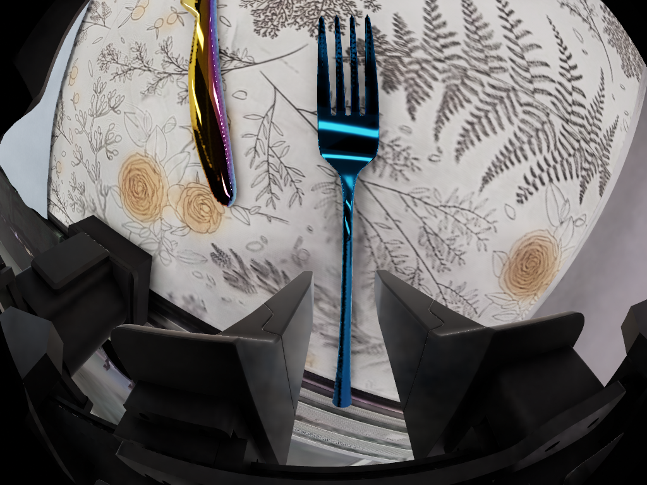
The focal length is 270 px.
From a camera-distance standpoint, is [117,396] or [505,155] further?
[117,396]

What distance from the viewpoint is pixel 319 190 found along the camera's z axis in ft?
0.371

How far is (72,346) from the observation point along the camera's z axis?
0.082 m

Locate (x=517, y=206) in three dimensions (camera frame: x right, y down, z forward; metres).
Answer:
(0.091, -0.017, 0.103)

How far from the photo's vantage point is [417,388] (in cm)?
6.4

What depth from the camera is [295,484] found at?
26 millimetres

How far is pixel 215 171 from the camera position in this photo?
10.9 cm

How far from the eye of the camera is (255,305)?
5.54 inches

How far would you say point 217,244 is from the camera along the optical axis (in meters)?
0.129

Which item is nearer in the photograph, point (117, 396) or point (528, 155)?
point (528, 155)

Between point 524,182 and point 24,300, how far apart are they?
0.233 m

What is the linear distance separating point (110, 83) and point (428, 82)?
0.166 meters

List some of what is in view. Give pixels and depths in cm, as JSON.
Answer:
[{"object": "shiny gold purple utensil", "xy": [205, 70], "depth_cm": 9.2}, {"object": "blue fork", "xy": [361, 144], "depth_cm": 10.1}]

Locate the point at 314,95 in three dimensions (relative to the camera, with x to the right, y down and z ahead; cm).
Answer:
(-0.4, -5.9, 9.8)

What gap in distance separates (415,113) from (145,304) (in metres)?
0.188

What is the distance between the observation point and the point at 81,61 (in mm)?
94

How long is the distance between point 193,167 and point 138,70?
67 millimetres

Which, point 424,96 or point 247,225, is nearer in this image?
point 424,96
